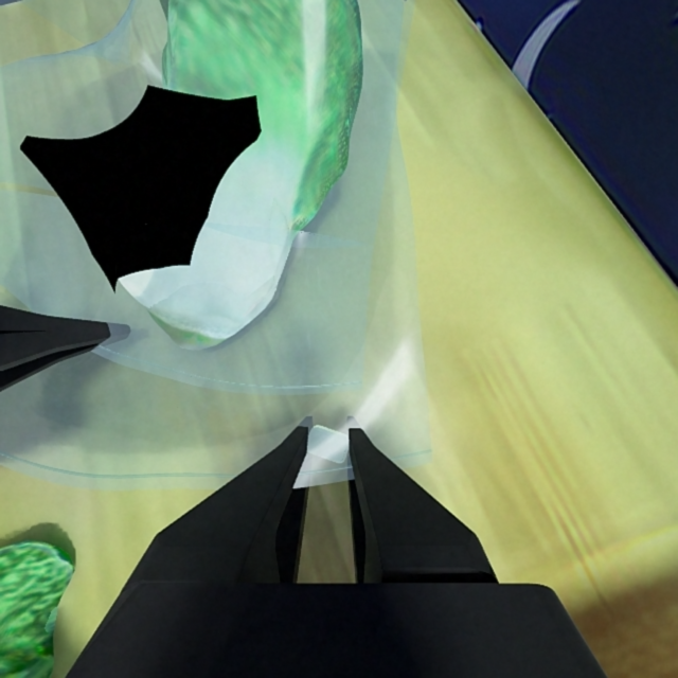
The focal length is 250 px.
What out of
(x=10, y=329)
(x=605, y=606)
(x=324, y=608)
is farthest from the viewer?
(x=605, y=606)

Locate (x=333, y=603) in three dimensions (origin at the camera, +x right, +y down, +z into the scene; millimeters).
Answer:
(-1, 40, 37)

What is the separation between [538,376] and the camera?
0.515 feet

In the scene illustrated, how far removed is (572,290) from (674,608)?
180mm

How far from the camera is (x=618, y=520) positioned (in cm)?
13.9

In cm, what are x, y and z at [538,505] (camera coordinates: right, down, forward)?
(11.3, 9.5, 14.1)

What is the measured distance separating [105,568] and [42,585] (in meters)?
0.027

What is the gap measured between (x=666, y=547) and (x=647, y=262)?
17.7cm

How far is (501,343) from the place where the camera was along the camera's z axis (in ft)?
0.531

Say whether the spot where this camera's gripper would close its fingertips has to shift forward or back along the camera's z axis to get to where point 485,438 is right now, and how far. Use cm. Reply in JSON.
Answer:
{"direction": "forward", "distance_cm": 2.8}

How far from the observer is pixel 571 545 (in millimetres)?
136

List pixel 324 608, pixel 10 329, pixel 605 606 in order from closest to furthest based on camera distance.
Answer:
pixel 324 608 < pixel 10 329 < pixel 605 606

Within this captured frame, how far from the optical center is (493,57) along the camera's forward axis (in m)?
0.220

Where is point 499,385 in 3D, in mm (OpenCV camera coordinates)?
(101, 29, 156)

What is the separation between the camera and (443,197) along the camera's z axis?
0.614 ft

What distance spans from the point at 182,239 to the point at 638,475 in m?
0.240

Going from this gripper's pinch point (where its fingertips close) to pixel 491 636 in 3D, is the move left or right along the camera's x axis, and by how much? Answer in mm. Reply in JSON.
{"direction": "right", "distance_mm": 25}

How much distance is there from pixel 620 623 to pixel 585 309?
17.3 centimetres

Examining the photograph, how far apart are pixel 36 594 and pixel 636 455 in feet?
1.101

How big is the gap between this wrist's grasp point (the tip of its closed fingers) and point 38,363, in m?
0.154

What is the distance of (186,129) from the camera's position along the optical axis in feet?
0.042

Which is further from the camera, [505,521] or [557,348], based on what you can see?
[557,348]

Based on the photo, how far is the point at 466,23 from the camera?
0.230 m

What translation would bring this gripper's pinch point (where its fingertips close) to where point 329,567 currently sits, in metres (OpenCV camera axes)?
(-0.001, 0.081, 0.014)

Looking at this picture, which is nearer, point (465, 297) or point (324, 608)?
point (324, 608)

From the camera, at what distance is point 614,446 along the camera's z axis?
14.8 centimetres

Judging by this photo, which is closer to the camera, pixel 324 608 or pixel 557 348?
pixel 324 608
